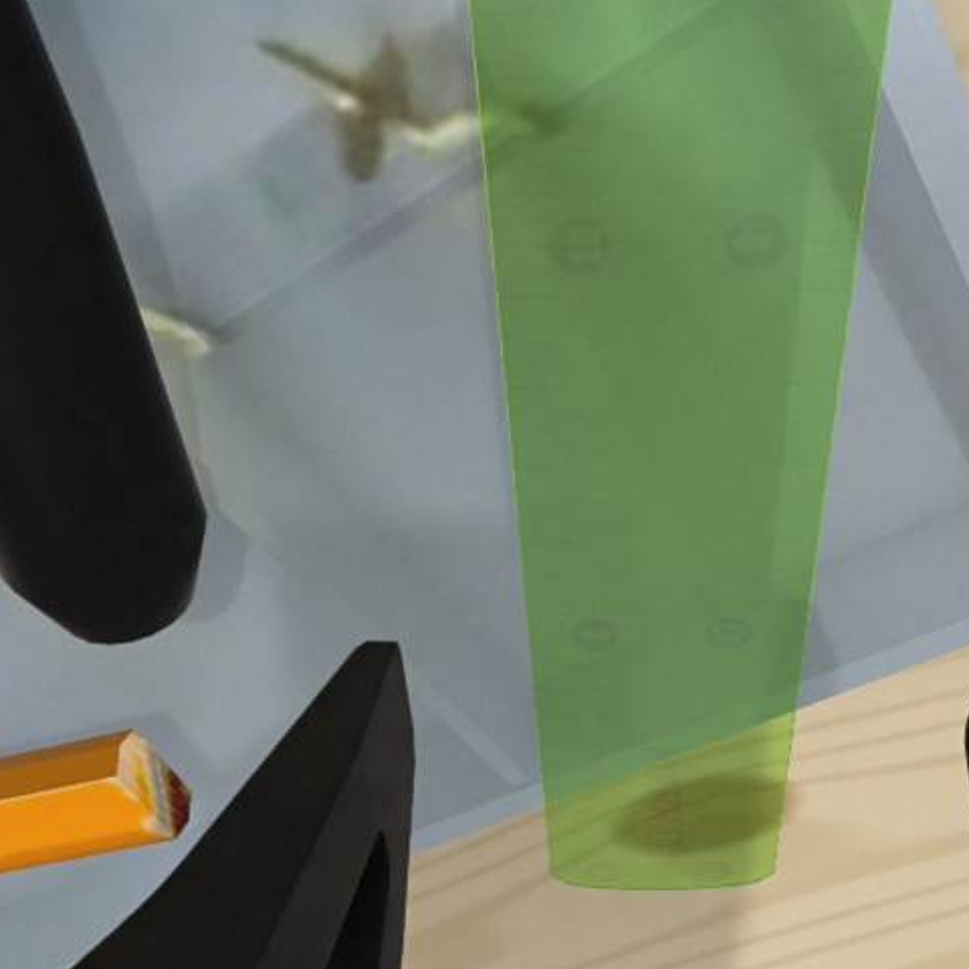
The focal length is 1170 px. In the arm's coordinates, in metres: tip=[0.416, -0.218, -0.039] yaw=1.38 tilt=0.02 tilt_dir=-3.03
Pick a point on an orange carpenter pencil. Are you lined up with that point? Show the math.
Orange carpenter pencil: pixel (25, 798)
Where the gripper would land: (672, 445)
Gap right in the image ≈ -0.083 m
Gap up in the image ≈ -0.052 m
Image right, in the arm's axes = (cos(yaw), sin(yaw)) = (cos(1.38), sin(1.38)) = (0.190, 0.982)
Image up, in the arm's axes = (-sin(yaw), cos(yaw)) = (-0.982, 0.190)
Move = gap right * image right + gap up * image up = -0.083 * (0.190, 0.982) + (-0.052) * (-0.982, 0.190) = (0.035, -0.091) m
New position = tip + move = (0.416, -0.218) + (0.035, -0.091) = (0.451, -0.309) m
Distance to move = sqrt(0.035^2 + (-0.091)^2) = 0.097 m
Lined up (within 0.02 m)? 0.097 >= 0.02, so no
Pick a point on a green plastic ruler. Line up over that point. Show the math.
Green plastic ruler: pixel (608, 156)
Where the gripper would land: (672, 445)
Gap right in the image ≈ -0.008 m
Gap up in the image ≈ 0.030 m
Image right, in the arm's axes = (cos(yaw), sin(yaw)) = (cos(1.38), sin(1.38)) = (0.190, 0.982)
Image up, in the arm's axes = (-sin(yaw), cos(yaw)) = (-0.982, 0.190)
Move = gap right * image right + gap up * image up = -0.008 * (0.190, 0.982) + 0.030 * (-0.982, 0.190) = (-0.031, -0.002) m
New position = tip + move = (0.416, -0.218) + (-0.031, -0.002) = (0.385, -0.220) m
Distance to move = sqrt((-0.031)^2 + (-0.002)^2) = 0.031 m
Lined up to begin with (within 0.02 m)? 0.031 >= 0.02, so no
